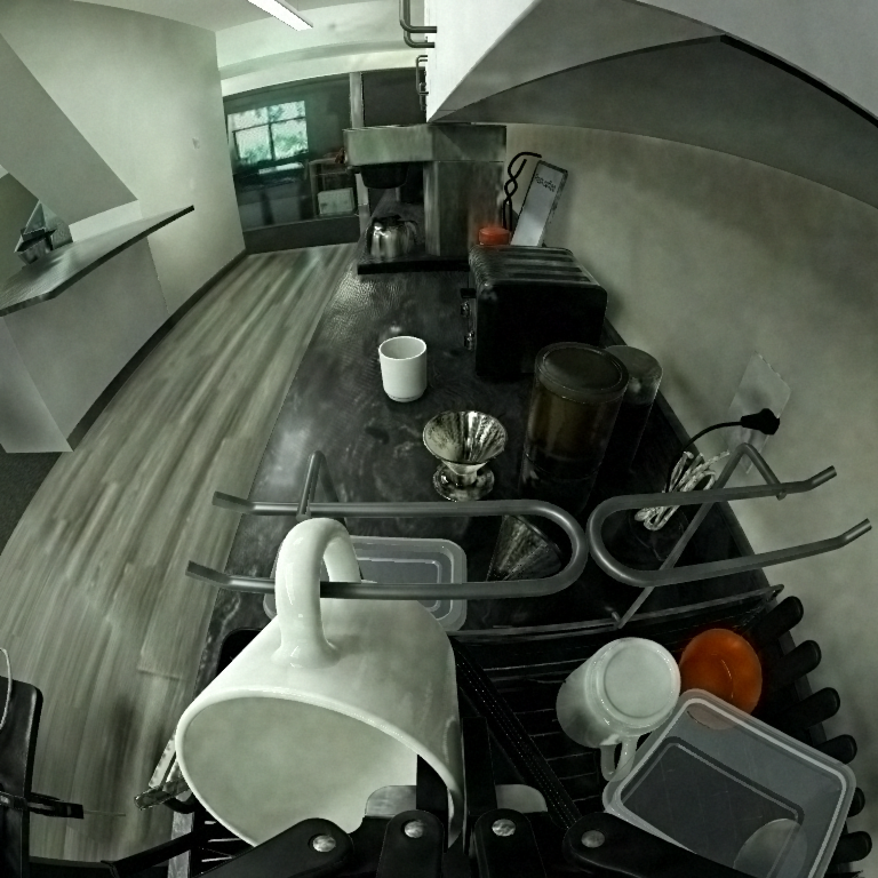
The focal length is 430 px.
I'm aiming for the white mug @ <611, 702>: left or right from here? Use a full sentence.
To center on the white mug @ <611, 702>, the arm must translate right.

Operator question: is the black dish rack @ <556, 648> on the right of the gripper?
Yes.

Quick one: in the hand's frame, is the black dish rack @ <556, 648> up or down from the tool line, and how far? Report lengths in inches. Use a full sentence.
For the arm to point straight at the black dish rack @ <556, 648>, its up/down shift in gripper coordinates is 3.0 inches down.

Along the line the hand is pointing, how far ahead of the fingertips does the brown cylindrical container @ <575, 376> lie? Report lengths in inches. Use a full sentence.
The remaining forward travel before the fingers are even with the brown cylindrical container @ <575, 376> is 13.0 inches.

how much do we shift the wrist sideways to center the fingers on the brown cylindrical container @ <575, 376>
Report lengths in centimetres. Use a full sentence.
Lining my fingers up with the brown cylindrical container @ <575, 376> takes a sideways move of 13.7 centimetres to the right.

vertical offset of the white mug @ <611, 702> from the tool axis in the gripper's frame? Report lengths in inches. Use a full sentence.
For the arm to point straight at the white mug @ <611, 702>, its up/down shift in the gripper's frame is 3.6 inches down.

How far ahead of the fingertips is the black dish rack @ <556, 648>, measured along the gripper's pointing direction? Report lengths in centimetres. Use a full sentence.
The forward offset of the black dish rack @ <556, 648> from the gripper's fingertips along the gripper's pointing direction is 17.5 centimetres.

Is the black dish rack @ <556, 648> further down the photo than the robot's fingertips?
No.

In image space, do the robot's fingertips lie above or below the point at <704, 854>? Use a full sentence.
In the photo, the robot's fingertips are above the point at <704, 854>.

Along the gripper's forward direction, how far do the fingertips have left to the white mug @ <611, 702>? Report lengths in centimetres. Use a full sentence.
Measured along the approach axis, the fingertips are short of the white mug @ <611, 702> by 11.8 centimetres.

